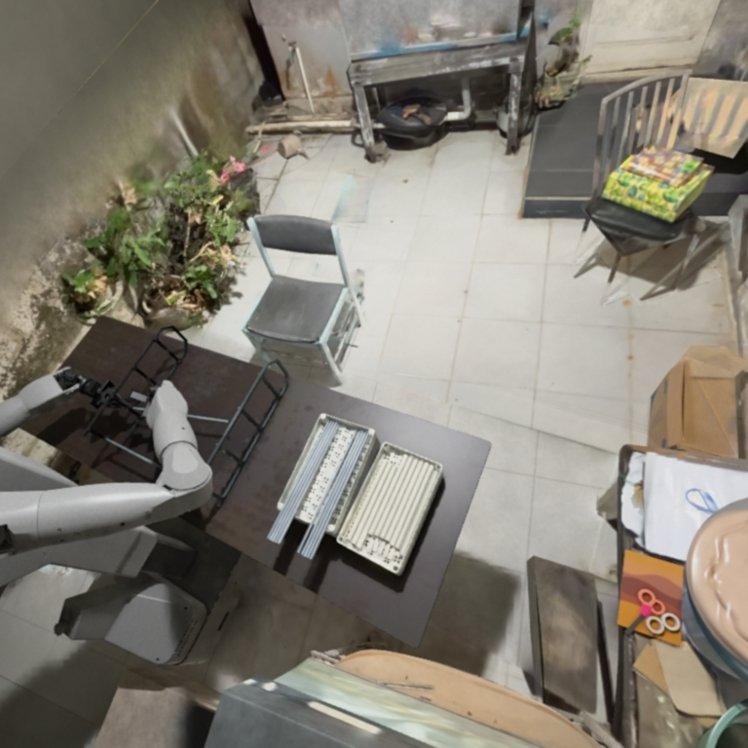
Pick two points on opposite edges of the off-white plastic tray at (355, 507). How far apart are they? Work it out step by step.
Real span ≈ 19.0 cm
Edge pixels: (360, 491), (421, 520)
Apparent span = √((421 - 360)² + (520 - 491)²) = 68 px
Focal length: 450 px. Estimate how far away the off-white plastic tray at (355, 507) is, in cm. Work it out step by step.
Distance from the camera = focal length · real span / apparent span = 450 · 19.0 / 68 = 125.7 cm
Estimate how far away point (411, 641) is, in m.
1.11
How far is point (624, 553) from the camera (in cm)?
134.1
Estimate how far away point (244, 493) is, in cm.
142.3
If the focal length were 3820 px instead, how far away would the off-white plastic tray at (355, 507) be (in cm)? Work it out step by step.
Distance from the camera = focal length · real span / apparent span = 3820 · 19.0 / 68 = 1067.4 cm
